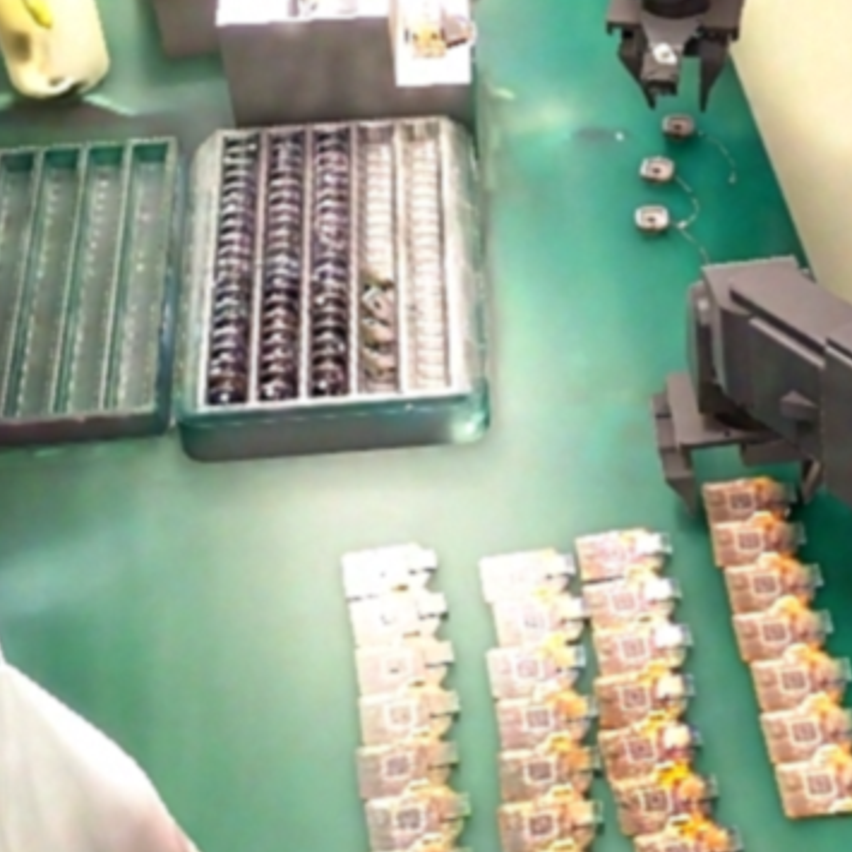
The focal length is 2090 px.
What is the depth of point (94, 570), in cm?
139.7
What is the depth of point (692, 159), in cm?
167.4
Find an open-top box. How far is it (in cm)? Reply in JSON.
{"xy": [414, 58], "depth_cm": 163.7}
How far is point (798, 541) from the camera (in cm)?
139.1
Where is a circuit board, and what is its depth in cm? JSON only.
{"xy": [723, 500], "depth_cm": 141.9}
